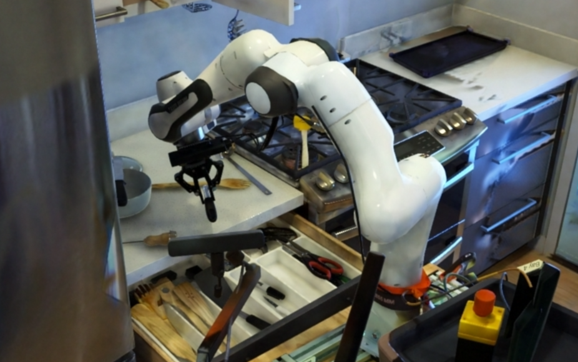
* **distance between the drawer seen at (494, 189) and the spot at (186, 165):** 1.5 m.
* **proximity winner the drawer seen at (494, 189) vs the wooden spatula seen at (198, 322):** The wooden spatula.
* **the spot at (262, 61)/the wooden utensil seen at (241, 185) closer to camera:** The spot at (262, 61).
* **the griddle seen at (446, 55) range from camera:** 3.1 m.
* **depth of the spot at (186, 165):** 2.0 m.
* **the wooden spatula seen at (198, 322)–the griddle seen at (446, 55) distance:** 1.7 m.
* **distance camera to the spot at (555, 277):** 1.5 m.
